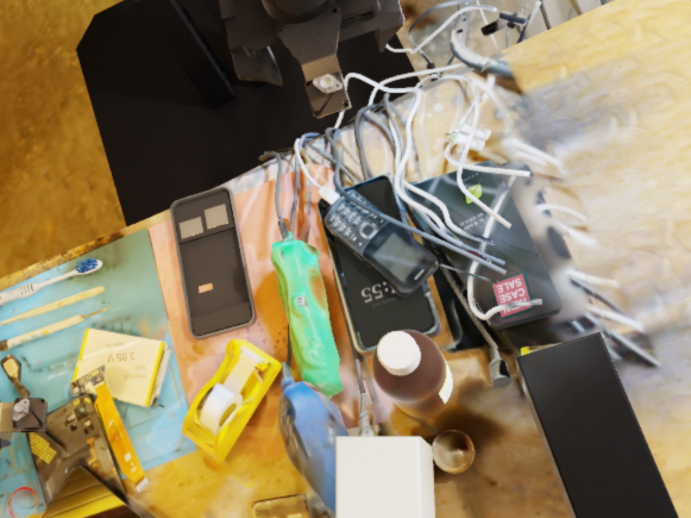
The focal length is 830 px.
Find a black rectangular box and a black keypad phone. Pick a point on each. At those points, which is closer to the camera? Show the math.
Black rectangular box: at (603, 442), depth ≈ 61.5 cm
Black keypad phone: at (382, 249), depth ≈ 76.1 cm
Compare the depths: 61.5 < 76.1
Closer: black rectangular box
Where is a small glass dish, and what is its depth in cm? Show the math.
Position in the image: (447, 443)
Edges: (453, 429), (453, 472)
Span in pixels = 472 - 429 = 43 px
Physical span ≈ 3.5 cm
Distance = focal length · physical span / span in pixels = 830 · 3.5 / 43 = 67.6 cm
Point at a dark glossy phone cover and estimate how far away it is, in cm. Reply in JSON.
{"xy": [89, 517], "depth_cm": 77.8}
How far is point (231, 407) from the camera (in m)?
0.753
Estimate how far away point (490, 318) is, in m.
0.726
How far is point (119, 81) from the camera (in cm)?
168.1
